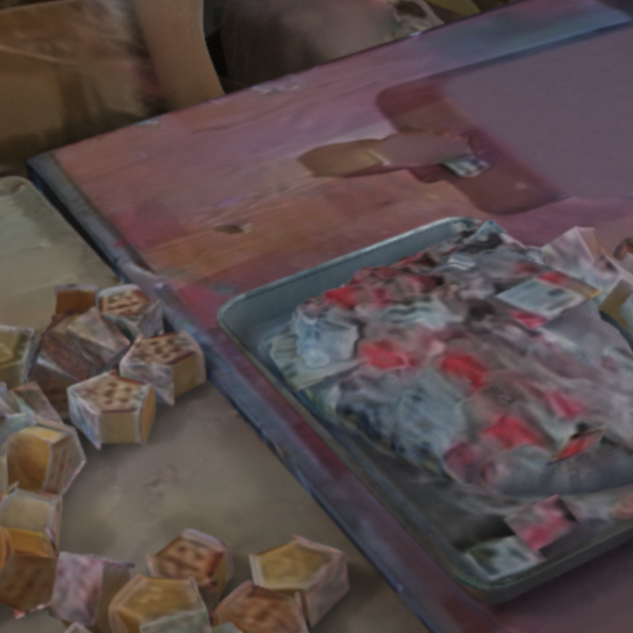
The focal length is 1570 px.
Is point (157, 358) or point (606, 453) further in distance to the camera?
point (157, 358)

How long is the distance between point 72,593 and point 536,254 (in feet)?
1.910

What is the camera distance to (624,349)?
4.775 ft

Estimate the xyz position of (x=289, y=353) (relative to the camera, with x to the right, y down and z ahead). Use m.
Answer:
(-0.026, 0.035, 1.514)

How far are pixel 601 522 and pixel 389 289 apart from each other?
319mm

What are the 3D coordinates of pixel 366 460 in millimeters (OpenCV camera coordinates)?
(46, 131, 1438)

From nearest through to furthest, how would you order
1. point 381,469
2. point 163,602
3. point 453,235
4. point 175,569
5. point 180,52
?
1. point 163,602
2. point 175,569
3. point 381,469
4. point 453,235
5. point 180,52

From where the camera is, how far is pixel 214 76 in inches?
82.95

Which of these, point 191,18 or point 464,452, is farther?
point 191,18

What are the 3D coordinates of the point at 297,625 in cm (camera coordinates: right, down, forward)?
(-1.5, 24.7, 126.2)

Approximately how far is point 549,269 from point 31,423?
20.43 inches

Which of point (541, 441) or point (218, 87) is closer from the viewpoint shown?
point (541, 441)

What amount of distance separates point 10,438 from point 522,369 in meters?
0.470

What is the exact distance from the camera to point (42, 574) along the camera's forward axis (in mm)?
1338

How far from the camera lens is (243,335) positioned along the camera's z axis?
63.10 inches

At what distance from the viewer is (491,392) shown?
1.418 m

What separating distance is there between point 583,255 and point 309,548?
43.7cm

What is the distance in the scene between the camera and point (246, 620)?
1.268m

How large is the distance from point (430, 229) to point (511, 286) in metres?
0.203

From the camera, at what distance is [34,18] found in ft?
6.261

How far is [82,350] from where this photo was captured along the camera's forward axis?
1551 mm

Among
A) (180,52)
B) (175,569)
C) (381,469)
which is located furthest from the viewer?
(180,52)

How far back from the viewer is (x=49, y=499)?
1.393 meters
